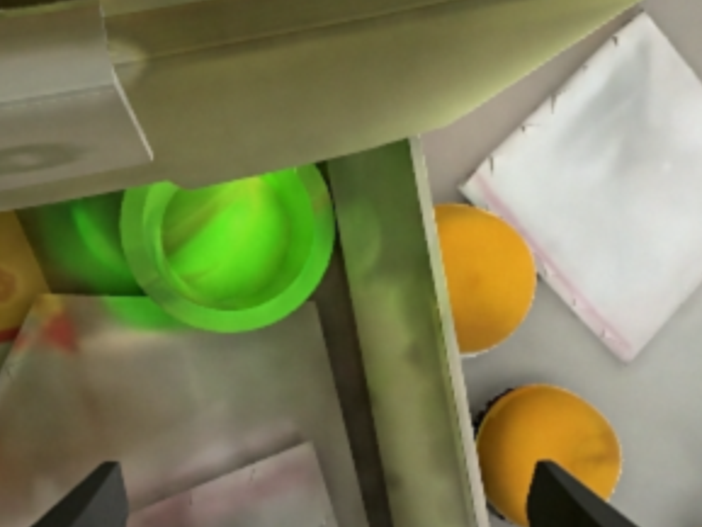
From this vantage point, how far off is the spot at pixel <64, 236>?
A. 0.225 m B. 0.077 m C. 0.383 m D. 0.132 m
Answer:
A
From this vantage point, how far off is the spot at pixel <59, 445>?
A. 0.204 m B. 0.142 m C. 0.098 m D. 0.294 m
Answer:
A
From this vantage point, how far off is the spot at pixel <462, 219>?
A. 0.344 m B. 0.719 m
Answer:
A
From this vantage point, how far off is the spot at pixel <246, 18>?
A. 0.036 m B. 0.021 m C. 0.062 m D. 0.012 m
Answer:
C
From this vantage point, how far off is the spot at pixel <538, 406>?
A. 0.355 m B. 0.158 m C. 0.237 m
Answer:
A
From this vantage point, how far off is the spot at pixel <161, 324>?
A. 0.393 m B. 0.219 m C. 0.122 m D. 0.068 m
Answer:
B
